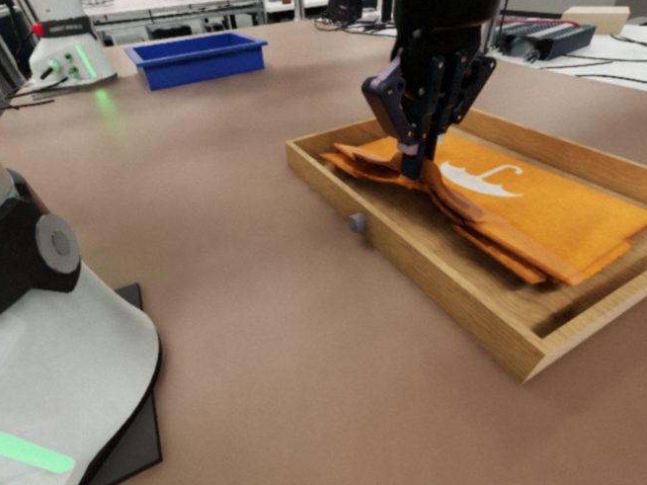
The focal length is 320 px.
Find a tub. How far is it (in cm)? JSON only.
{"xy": [241, 53], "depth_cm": 89.1}
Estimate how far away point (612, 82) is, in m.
0.677
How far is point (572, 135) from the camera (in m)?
0.501
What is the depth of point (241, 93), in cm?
77.7
